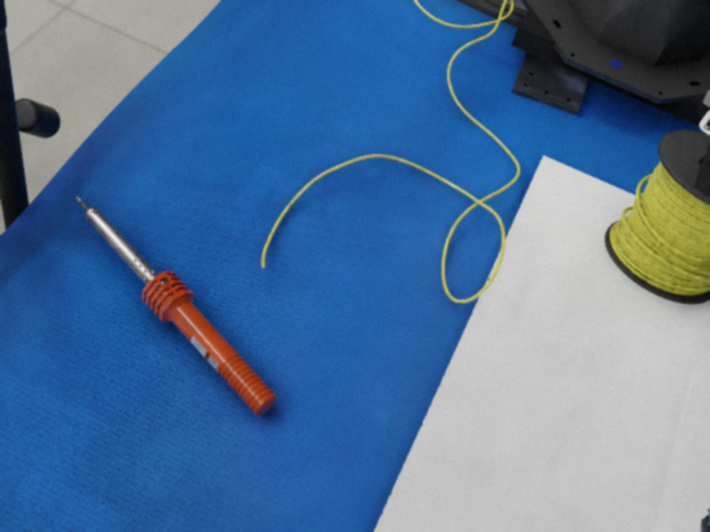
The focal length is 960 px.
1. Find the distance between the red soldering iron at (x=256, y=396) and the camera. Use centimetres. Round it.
58 centimetres.
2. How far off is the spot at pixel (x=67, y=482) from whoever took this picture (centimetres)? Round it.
55 centimetres.
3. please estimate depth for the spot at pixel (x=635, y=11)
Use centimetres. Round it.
80 centimetres.
